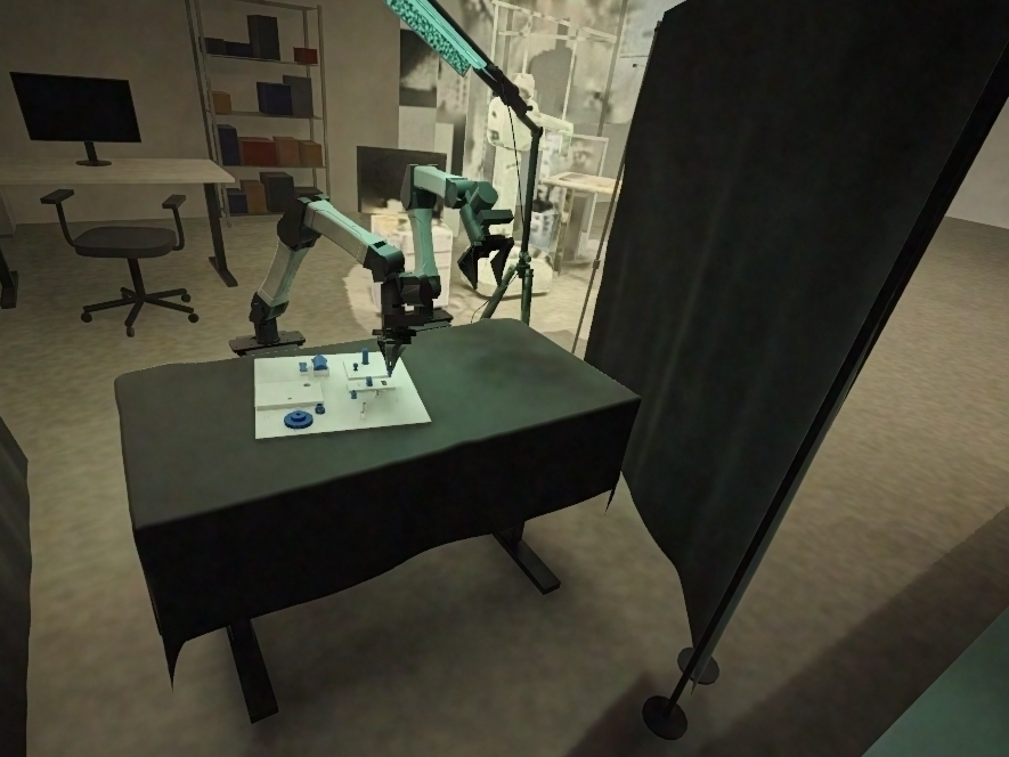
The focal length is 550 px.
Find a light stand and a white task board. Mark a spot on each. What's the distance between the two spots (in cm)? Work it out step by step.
Light stand: at (436, 31), depth ≈ 124.3 cm
White task board: at (342, 410), depth ≈ 127.7 cm
Difference across the image ≈ 88.5 cm
Depth difference = 127.7 - 124.3 = 3.4 cm
Distance = √(difference across the image² + depth difference²) = √(88.5² + 3.4²) = 88.6 cm
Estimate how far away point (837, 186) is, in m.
1.171
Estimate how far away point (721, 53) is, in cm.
177.8
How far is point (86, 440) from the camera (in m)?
2.325
